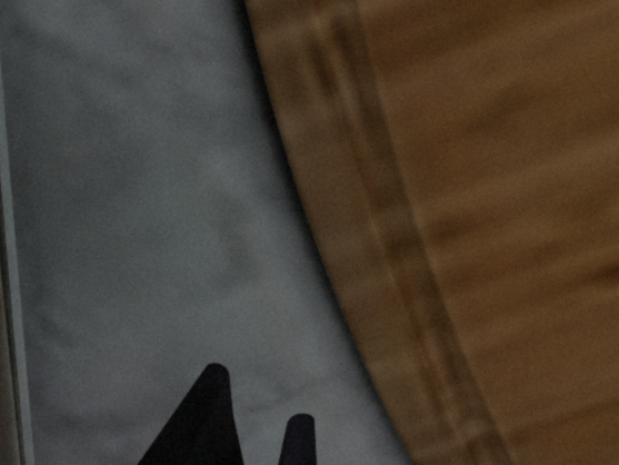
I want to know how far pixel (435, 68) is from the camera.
roughly 11.7 in

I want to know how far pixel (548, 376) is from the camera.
roughly 13.6 in

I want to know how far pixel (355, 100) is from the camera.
roughly 11.9 in

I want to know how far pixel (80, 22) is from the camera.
roughly 11.9 in

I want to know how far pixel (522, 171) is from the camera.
roughly 12.4 in

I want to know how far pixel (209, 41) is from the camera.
roughly 12.2 in

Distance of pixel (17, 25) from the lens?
roughly 11.9 in

